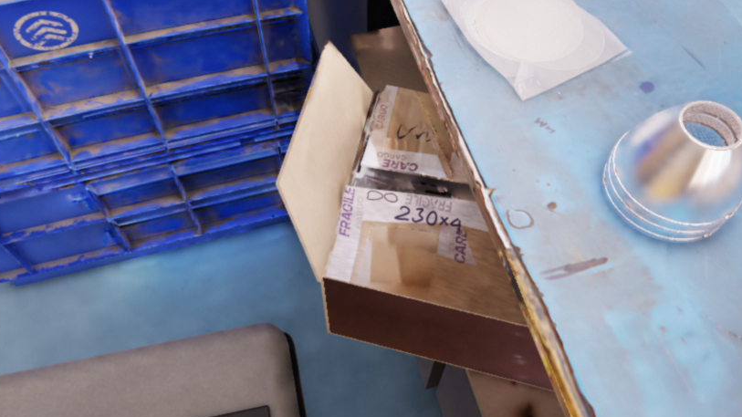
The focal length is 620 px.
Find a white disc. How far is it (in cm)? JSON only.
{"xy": [551, 33], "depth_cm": 42.8}
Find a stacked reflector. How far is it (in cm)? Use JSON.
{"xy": [662, 161], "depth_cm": 32.5}
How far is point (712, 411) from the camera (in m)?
0.30
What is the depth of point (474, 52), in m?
0.44
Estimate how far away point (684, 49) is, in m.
0.43
